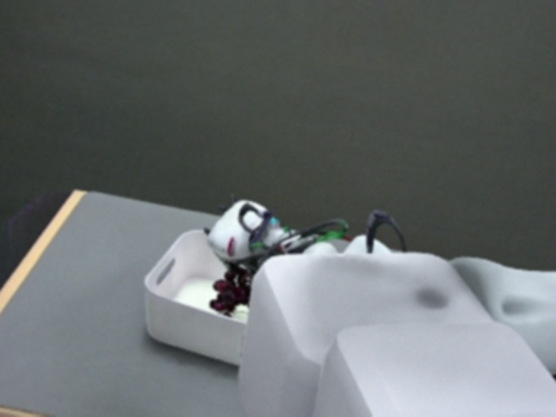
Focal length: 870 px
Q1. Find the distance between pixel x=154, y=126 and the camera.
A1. Roughly 1.79 metres from the viewpoint.

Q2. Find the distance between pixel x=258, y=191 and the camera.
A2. It's about 1.84 metres away.

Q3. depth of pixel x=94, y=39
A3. Approximately 1.72 metres.

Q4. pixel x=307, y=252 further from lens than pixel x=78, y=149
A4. no

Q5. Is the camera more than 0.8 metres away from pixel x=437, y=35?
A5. yes

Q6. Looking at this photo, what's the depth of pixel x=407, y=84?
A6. Close to 1.70 metres.

